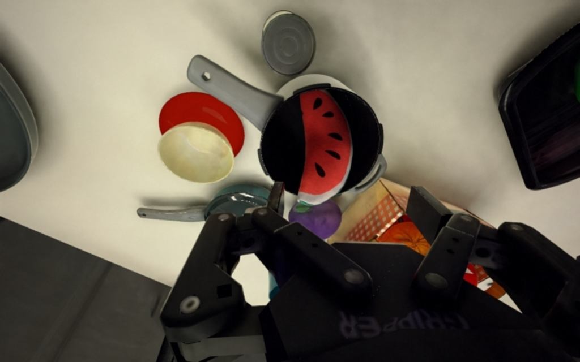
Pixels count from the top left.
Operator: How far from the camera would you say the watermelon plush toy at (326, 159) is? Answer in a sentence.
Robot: Seen from the camera, the watermelon plush toy at (326, 159) lies at a depth of 21.6 cm.
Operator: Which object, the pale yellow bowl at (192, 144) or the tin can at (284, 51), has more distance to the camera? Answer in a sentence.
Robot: Comparing the pale yellow bowl at (192, 144) with the tin can at (284, 51), the object at greater depth is the pale yellow bowl.
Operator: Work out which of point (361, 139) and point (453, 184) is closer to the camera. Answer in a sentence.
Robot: Checking point (361, 139) against point (453, 184), the one with less depth is point (361, 139).
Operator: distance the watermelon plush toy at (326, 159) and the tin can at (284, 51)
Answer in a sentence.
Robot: Going straight from the watermelon plush toy at (326, 159) to the tin can at (284, 51) covers 9.8 cm.
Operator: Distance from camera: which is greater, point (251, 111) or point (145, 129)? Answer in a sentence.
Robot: Between point (251, 111) and point (145, 129), the greater distance from the camera belongs to point (145, 129).
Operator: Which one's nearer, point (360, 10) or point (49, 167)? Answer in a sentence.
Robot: When point (360, 10) and point (49, 167) are compared by distance to the camera, the closer is point (360, 10).
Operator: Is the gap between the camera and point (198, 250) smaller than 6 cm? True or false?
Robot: false
